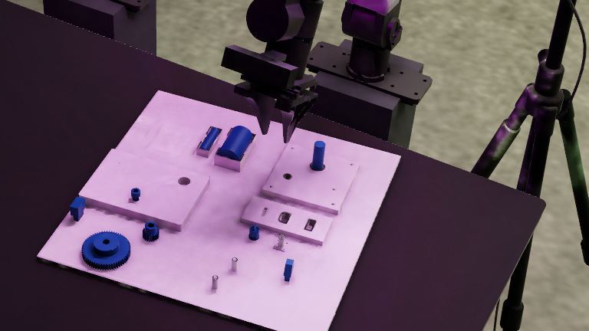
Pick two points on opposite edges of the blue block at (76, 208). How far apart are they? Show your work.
Physical span ≈ 3.1 cm
Opposite edges: (73, 219), (80, 197)
Span in the image = √((80 - 73)² + (219 - 197)²) = 23 px
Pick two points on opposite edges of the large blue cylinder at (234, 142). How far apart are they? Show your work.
Physical span ≈ 3.1 cm
Opposite edges: (227, 137), (246, 149)
Span in the image = √((246 - 227)² + (149 - 137)²) = 22 px
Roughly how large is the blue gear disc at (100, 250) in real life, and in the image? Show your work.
Physical span ≈ 6.2 cm
Opposite edges: (81, 250), (130, 250)
Span in the image = 130 - 81 = 49 px
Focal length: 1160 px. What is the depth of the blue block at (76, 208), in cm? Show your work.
Distance = focal length × physical span / span in the image = 1160 × 3.1 / 23 = 156.3 cm
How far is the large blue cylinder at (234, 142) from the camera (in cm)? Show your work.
Distance = focal length × physical span / span in the image = 1160 × 3.1 / 22 = 163.5 cm
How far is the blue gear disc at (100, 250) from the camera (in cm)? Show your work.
Distance = focal length × physical span / span in the image = 1160 × 6.2 / 49 = 146.8 cm
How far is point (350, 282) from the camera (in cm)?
149.5
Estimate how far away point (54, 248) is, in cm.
149.3
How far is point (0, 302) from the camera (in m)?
1.43
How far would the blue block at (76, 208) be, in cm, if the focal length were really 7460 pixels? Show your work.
Distance = focal length × physical span / span in the image = 7460 × 3.1 / 23 = 1005.5 cm
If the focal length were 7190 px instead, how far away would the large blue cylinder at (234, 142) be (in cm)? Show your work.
Distance = focal length × physical span / span in the image = 7190 × 3.1 / 22 = 1013.1 cm
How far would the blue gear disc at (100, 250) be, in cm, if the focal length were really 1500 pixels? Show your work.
Distance = focal length × physical span / span in the image = 1500 × 6.2 / 49 = 189.8 cm
